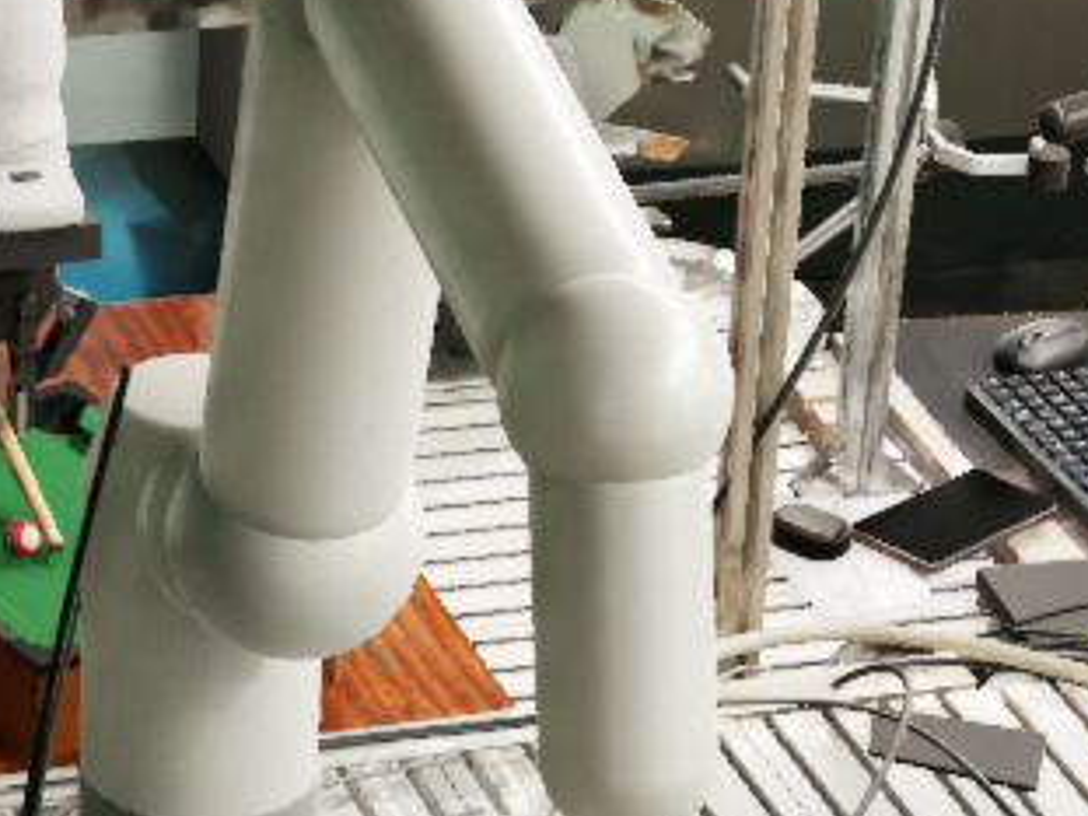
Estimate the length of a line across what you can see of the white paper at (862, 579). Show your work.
Physical size ≈ 9.0 cm
Edge pixels: (791, 579), (919, 579)
Size in pixels = 919 - 791 = 128 px
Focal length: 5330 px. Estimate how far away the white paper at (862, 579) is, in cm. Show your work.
Distance = focal length × physical size / size in pixels = 5330 × 9.0 / 128 = 374.8 cm
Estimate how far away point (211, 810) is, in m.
2.911
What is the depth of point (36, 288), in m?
3.561
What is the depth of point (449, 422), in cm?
390.7
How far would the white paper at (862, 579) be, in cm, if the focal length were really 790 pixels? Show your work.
Distance = focal length × physical size / size in pixels = 790 × 9.0 / 128 = 55.5 cm
